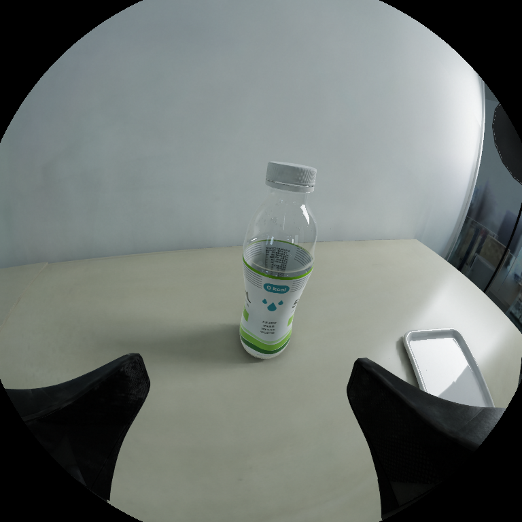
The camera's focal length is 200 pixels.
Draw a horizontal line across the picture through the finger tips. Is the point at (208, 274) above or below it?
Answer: Above
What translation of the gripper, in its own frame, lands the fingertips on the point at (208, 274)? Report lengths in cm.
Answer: 9.7 centimetres to the left; 2.8 centimetres down; 30.7 centimetres forward
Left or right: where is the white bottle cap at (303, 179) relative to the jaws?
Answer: Right
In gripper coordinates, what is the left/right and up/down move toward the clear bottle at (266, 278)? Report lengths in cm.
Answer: 1.1 centimetres to the right; 2.3 centimetres up
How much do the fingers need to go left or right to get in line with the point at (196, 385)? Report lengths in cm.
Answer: 7.0 centimetres to the left
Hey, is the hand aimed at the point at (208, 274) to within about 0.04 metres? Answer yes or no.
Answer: No
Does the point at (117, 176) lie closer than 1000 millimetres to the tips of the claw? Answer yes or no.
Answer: Yes
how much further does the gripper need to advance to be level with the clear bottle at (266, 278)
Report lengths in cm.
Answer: ~9.3 centimetres
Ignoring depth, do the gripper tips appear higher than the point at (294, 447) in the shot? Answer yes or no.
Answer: Yes
